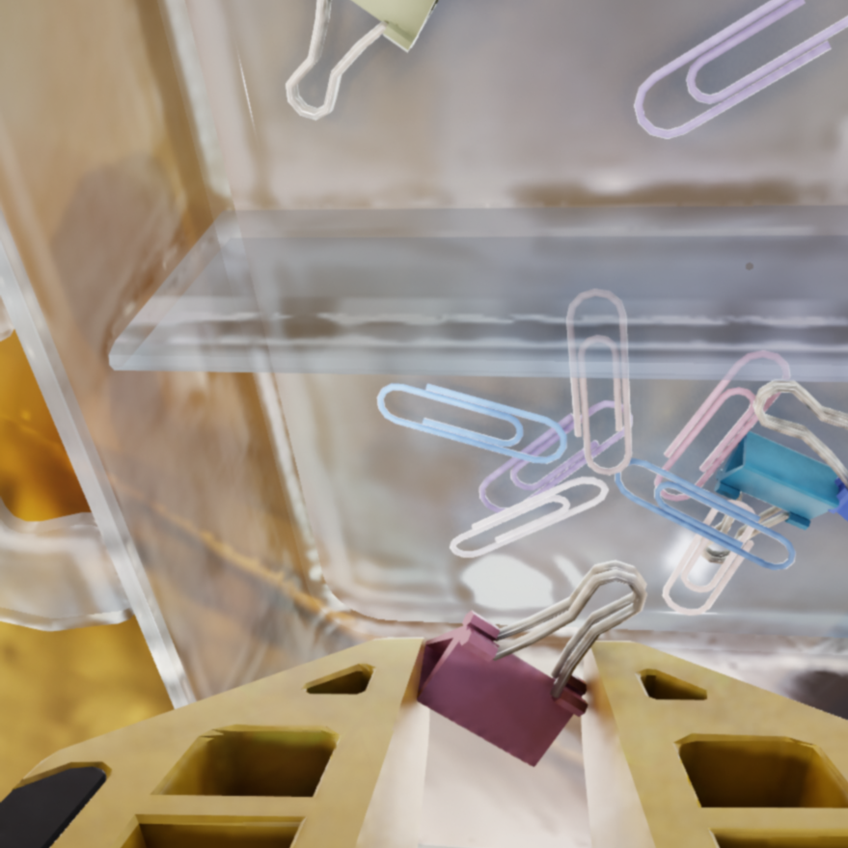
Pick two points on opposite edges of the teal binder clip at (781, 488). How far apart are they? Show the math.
Actual size ≈ 1.6 cm
Edges: (725, 464), (827, 509)
Size in the image = √((827 − 725)² + (509 − 464)²) = 111 px
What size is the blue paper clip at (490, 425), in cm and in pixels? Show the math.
Actual size ≈ 2.8 cm
Edges: (379, 394), (566, 447)
Size in the image = √((566 − 379)² + (447 − 394)²) = 194 px
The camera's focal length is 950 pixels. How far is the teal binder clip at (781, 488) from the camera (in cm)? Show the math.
Distance = focal length × actual size / size in the image = 950 × 1.6 / 111 = 13.7 cm
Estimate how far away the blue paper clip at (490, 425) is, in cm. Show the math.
Distance = focal length × actual size / size in the image = 950 × 2.8 / 194 = 13.7 cm
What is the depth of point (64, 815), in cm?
6.4
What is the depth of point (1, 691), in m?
0.201
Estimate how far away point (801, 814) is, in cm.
6.4
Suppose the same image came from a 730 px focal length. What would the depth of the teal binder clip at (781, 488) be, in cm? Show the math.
Distance = focal length × actual size / size in the image = 730 × 1.6 / 111 = 10.5 cm
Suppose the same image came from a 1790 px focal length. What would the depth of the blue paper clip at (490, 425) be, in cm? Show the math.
Distance = focal length × actual size / size in the image = 1790 × 2.8 / 194 = 25.8 cm
